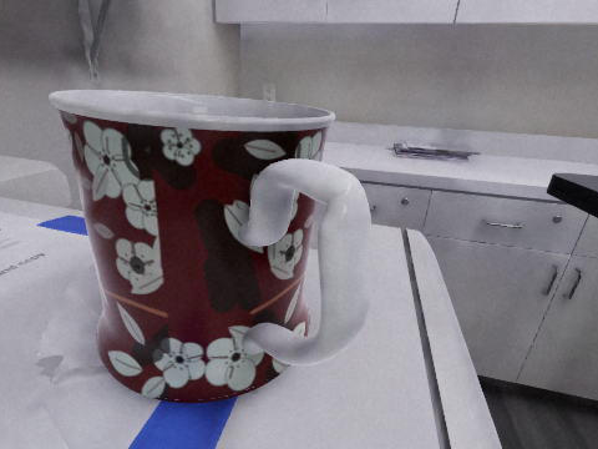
In terms of distance to the camera, between the point at (300, 75) and the drawer at (454, 208) the larger belongs to the point at (300, 75).
The z-distance from the camera to the point at (520, 44) is 54.2 inches.
A straight line from the drawer at (454, 208) to the point at (517, 222) would be 7.7 inches long.
The actual distance between the point at (300, 75) and the point at (318, 419) is close to 66.7 inches.
The distance from the camera to the point at (272, 272) is 4.0 inches.
Comparing how far the point at (517, 222) and the point at (434, 439) are from the camera, the farther is the point at (517, 222).
In camera coordinates, the point at (318, 419) has a depth of 4.2 inches.
The range from the camera to the point at (171, 131) is 2.9 inches.
